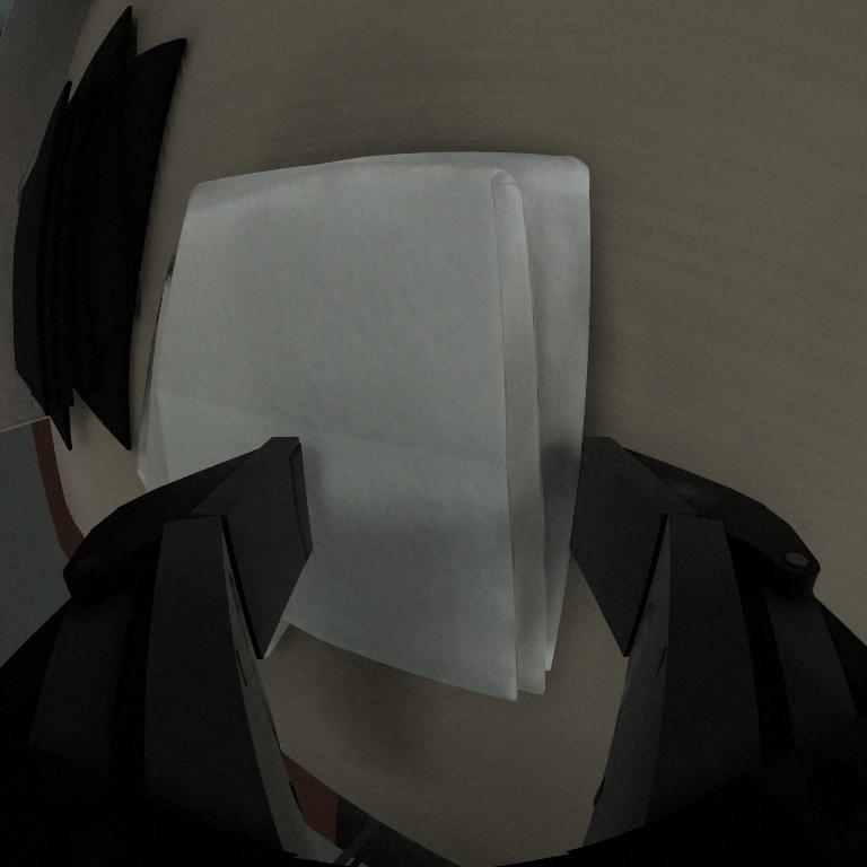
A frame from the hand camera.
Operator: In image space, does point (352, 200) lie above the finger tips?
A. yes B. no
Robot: A
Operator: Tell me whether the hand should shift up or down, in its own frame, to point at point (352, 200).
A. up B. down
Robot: A
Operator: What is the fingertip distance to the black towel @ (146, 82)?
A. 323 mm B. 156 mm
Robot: A
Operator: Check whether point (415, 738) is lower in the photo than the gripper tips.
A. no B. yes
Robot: B
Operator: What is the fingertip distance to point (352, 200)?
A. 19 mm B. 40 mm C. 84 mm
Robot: C
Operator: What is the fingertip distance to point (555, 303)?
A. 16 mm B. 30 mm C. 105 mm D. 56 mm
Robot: D
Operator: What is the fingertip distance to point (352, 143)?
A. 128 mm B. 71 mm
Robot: A
